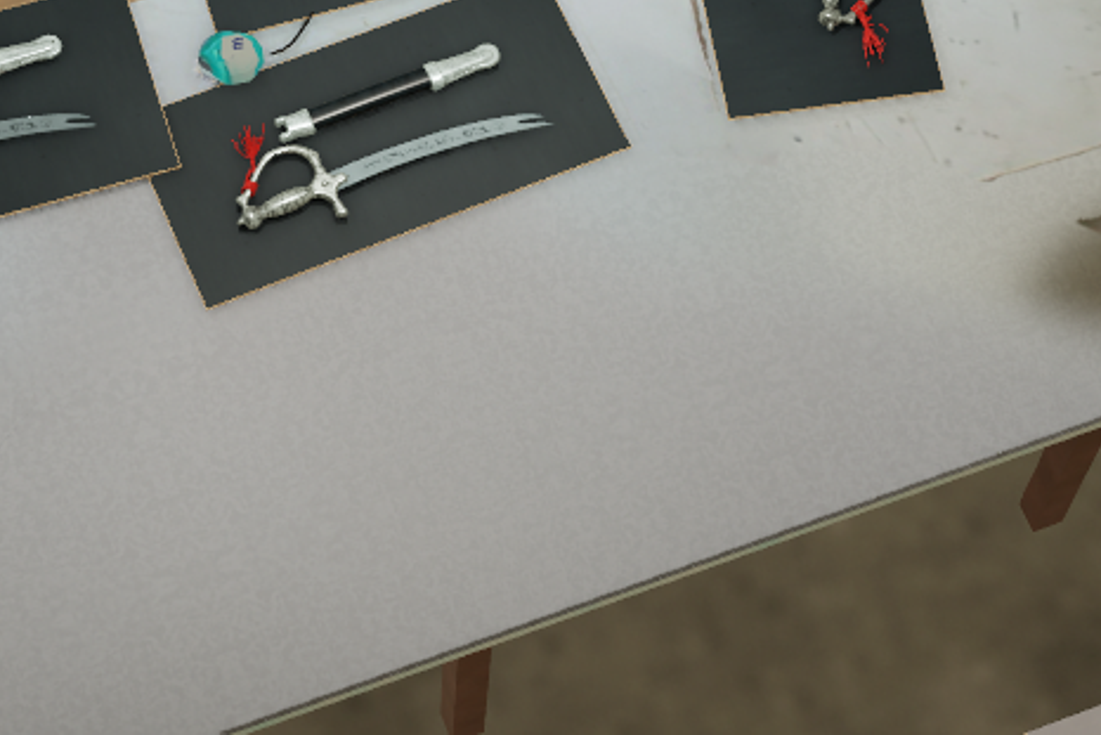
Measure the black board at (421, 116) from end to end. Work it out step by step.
True size ≈ 52.1 cm
Edges: (165, 215), (585, 54)
Apparent size = √((585 − 165)² + (215 − 54)²) = 450 px
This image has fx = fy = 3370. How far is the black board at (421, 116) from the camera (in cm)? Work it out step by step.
Distance from the camera = focal length × true size ÷ apparent size = 3370 × 52.1 ÷ 450 = 390.2 cm
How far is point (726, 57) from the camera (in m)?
3.922
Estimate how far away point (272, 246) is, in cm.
378.7
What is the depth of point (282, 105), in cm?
386.8
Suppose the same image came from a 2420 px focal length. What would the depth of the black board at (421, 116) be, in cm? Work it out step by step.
Distance from the camera = focal length × true size ÷ apparent size = 2420 × 52.1 ÷ 450 = 280.2 cm
